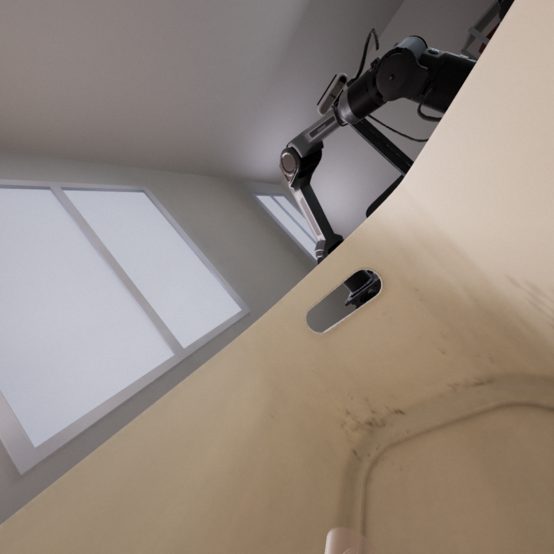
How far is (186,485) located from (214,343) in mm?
1364

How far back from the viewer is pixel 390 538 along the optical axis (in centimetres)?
12.2

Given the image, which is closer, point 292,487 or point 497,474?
point 497,474

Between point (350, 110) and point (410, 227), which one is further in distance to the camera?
point (350, 110)

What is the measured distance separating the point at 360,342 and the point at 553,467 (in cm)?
10.8

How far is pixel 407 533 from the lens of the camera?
0.387ft

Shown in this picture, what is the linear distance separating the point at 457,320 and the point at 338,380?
0.347 feet

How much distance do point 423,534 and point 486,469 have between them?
0.048 meters

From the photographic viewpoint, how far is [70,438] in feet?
2.593

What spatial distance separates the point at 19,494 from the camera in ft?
2.234

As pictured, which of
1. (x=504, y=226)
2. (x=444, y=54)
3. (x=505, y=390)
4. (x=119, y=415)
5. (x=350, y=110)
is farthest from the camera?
(x=119, y=415)

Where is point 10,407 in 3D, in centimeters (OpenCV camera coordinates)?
(-94.2, 45.9, 75.5)

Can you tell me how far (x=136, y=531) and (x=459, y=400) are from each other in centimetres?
20.1

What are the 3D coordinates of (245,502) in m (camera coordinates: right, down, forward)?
(-0.017, 0.125, 0.118)

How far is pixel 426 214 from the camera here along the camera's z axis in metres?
0.118

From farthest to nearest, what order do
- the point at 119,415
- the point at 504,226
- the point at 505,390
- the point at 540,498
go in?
1. the point at 119,415
2. the point at 505,390
3. the point at 540,498
4. the point at 504,226

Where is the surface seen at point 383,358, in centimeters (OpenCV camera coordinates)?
(8.9, 6.8, 17.9)

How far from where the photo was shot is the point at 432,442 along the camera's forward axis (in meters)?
0.149

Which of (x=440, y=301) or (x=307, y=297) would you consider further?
(x=307, y=297)

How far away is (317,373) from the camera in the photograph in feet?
0.656

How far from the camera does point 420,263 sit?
147 millimetres

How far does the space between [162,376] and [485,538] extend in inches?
50.47

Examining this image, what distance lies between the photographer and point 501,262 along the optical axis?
83 millimetres
